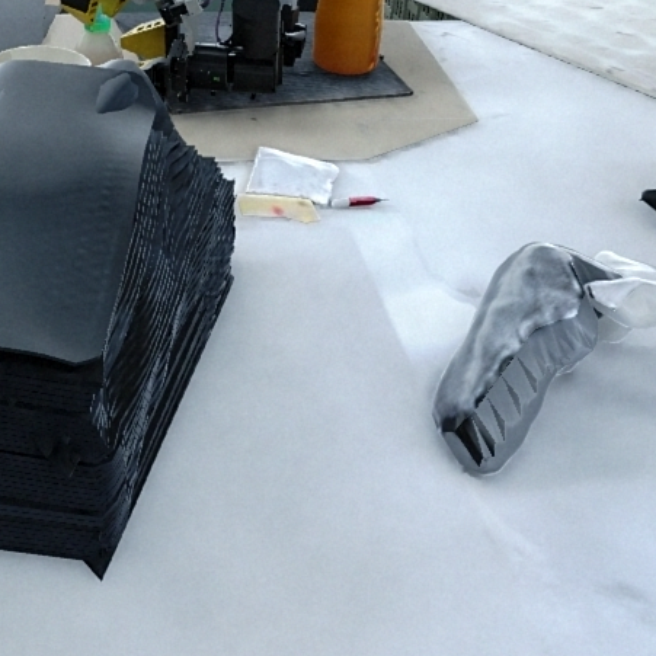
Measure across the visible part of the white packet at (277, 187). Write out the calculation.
Physical size: about 9.1 cm
Edge pixels: (250, 180), (328, 200)
Size in pixels = sqrt((328 - 250)^2 + (200 - 180)^2) = 81 px
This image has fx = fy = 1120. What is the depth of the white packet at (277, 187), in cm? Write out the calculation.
Depth = focal length * physical size / size in pixels = 1120 * 9.1 / 81 = 125.8 cm
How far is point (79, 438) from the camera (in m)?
0.70
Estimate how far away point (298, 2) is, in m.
1.77
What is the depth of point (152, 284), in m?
0.82
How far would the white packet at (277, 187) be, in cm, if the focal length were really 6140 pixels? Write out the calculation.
Depth = focal length * physical size / size in pixels = 6140 * 9.1 / 81 = 689.8 cm
